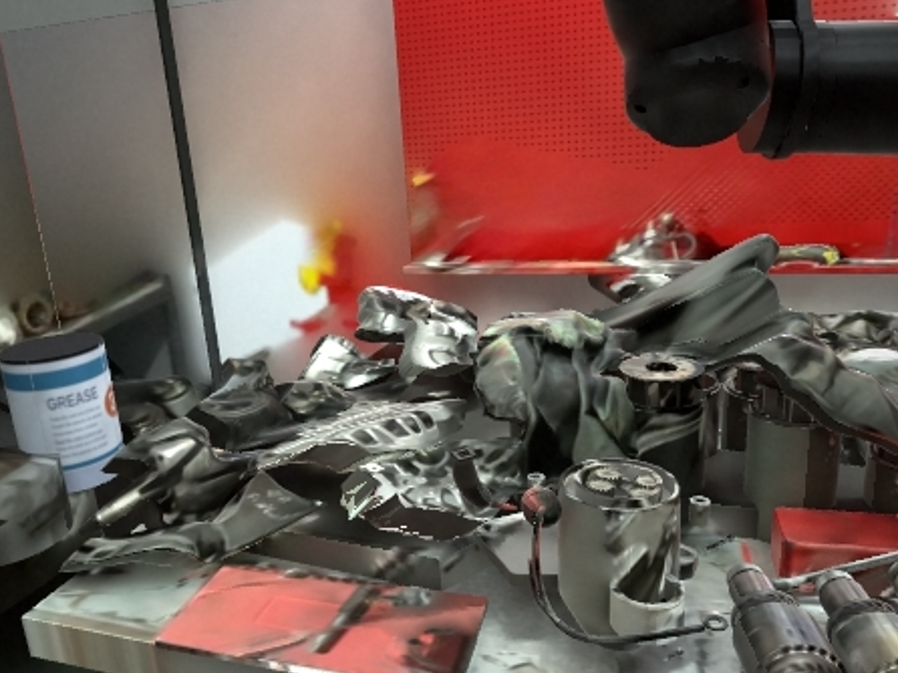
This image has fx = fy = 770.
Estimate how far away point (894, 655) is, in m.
0.47
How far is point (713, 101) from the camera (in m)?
0.41
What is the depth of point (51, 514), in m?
0.97
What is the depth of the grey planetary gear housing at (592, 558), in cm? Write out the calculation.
True size ≈ 13.6 cm
Opposite edges: (562, 473), (625, 650)
Size in pixels = √((625 − 562)² + (650 − 473)²) = 188 px
Depth = focal length × true size ÷ size in pixels = 770 × 13.6 ÷ 188 = 55.7 cm
